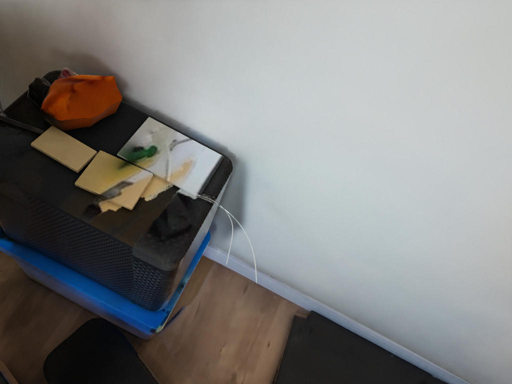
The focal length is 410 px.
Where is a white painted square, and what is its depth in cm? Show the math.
Location: (161, 151)
Endpoints: (132, 135), (211, 177)
Apparent size = √((211 - 132)² + (177 - 135)²) = 89 px
Actual size ≈ 18.6 cm
Depth = focal length × actual size / apparent size = 410 × 18.6 / 89 = 85.7 cm
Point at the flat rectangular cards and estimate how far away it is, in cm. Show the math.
Location: (103, 173)
Endpoints: (33, 141), (142, 193)
Apparent size = √((142 - 33)² + (193 - 141)²) = 121 px
Actual size ≈ 22.7 cm
Depth = focal length × actual size / apparent size = 410 × 22.7 / 121 = 76.9 cm
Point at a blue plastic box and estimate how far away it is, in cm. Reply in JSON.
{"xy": [30, 263], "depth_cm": 96.1}
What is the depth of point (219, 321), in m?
1.240
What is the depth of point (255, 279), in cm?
132.5
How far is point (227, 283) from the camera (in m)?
1.313
